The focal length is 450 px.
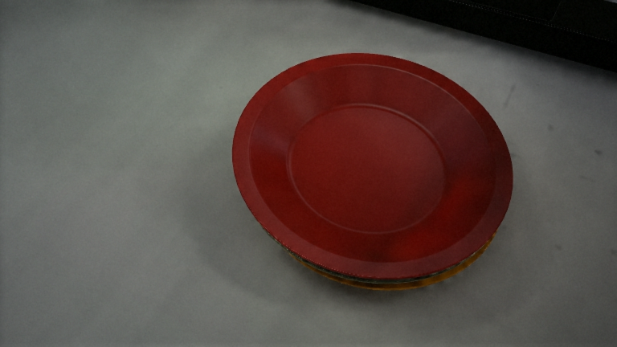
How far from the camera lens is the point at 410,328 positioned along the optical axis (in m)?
0.257

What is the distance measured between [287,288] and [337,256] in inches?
1.89

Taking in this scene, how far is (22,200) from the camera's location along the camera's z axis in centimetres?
31.4

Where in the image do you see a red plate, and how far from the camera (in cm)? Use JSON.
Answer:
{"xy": [414, 144], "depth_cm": 31.3}

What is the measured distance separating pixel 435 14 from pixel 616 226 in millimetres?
240

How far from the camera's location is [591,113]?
36.6 centimetres

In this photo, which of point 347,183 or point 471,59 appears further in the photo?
point 471,59

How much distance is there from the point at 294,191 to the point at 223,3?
10.94 inches

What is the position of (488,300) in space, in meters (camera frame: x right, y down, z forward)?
(0.107, 0.076, 0.267)

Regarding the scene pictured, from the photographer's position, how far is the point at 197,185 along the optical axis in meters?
0.322

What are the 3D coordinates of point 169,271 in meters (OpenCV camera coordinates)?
(-0.086, 0.061, 0.280)

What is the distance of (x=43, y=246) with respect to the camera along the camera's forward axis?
0.291 meters

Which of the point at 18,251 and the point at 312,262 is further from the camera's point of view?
the point at 18,251

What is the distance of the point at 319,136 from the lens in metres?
0.313

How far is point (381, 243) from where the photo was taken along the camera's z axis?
261mm

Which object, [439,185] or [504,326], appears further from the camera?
[439,185]

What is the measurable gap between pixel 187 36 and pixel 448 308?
1.108ft

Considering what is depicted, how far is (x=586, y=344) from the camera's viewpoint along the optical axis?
0.251 m
